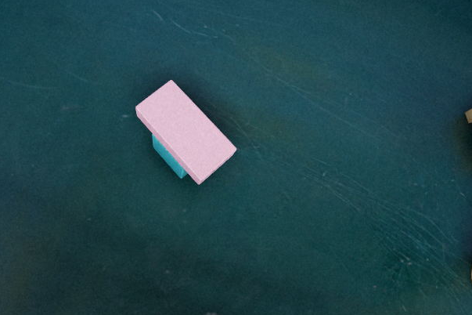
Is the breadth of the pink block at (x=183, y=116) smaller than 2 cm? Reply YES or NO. NO
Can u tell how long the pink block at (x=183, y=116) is approximately 5.8 cm
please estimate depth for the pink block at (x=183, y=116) approximately 20.4 cm
